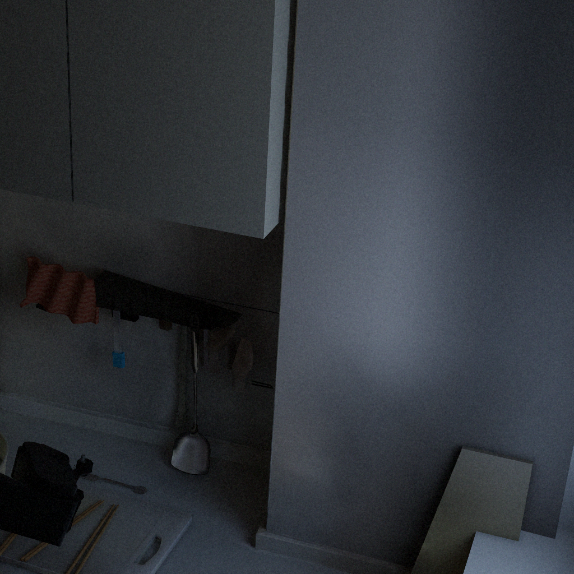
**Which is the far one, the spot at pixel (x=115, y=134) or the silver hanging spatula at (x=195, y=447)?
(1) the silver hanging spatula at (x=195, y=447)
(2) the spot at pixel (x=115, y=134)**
1

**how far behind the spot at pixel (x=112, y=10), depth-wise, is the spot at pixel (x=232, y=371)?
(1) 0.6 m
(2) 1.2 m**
1

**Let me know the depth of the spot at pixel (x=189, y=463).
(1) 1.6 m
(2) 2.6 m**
2

